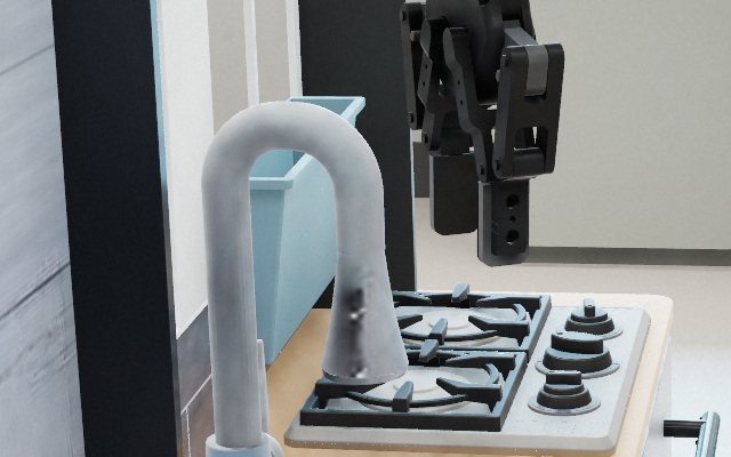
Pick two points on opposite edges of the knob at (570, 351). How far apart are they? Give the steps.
Actual span ≈ 4.5 cm
Opposite edges: (546, 349), (610, 355)
Span in pixels = √((610 − 546)² + (355 − 349)²) = 64 px
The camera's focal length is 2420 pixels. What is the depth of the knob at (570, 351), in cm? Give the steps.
Distance = focal length × actual span / span in pixels = 2420 × 4.5 / 64 = 170.2 cm
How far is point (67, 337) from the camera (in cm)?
119.0
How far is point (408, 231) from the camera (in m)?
1.85
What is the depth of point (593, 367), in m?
1.67
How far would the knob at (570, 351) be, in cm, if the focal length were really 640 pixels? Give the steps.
Distance = focal length × actual span / span in pixels = 640 × 4.5 / 64 = 45.0 cm
